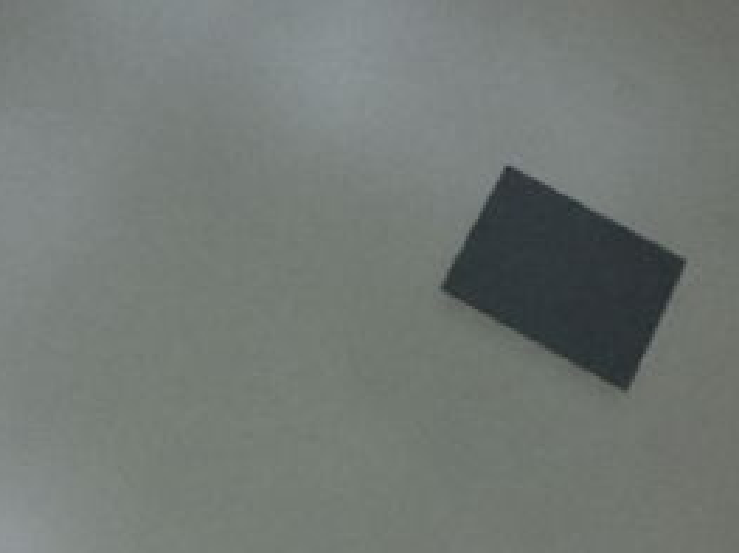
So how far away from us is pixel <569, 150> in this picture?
85 mm

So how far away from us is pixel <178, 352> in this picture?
73 mm

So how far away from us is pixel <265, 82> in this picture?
82 mm

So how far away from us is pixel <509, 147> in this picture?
84 mm

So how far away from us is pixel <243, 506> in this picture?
70 mm

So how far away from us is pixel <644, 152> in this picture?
86 mm

